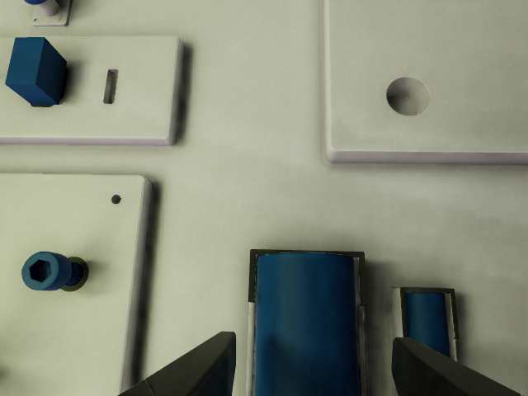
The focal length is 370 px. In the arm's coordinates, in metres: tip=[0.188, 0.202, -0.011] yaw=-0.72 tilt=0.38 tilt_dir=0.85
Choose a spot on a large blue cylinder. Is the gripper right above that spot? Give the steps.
Large blue cylinder: at (313, 308)
Going straight down, the gripper lands at: (311, 351)
Offset right in the image ~ 0.001 m
Offset up in the image ~ 0.011 m
Image right, in the arm's axes = (cos(yaw), sin(yaw)) = (cos(-0.72), sin(-0.72)) = (0.752, -0.659)
Image up, in the arm's axes = (-sin(yaw), cos(yaw)) = (0.659, 0.752)
Move = offset right * image right + offset up * image up = 0.001 * (0.752, -0.659) + 0.011 * (0.659, 0.752) = (0.008, 0.008) m
Target = tip + move = (0.188, 0.202) + (0.008, 0.008) = (0.196, 0.210) m
Length of the move = sqrt(0.008**2 + 0.008**2) = 0.011 m
Lined up (within 0.02 m)? 0.011 < 0.02, so yes
